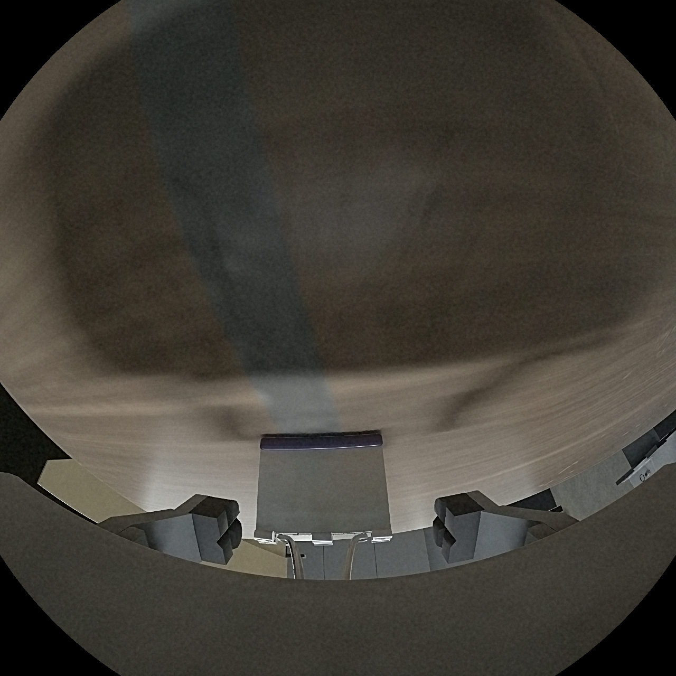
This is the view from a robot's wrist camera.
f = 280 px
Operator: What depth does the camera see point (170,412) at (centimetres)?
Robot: Maybe 8.9 cm.
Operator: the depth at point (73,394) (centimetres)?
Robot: That's 8.5 cm.
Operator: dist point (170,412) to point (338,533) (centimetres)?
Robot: Roughly 7.4 cm in a straight line.
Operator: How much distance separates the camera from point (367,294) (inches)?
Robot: About 2.5 in.
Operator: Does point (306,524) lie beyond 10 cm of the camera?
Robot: no
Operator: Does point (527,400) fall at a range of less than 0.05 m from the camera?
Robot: no
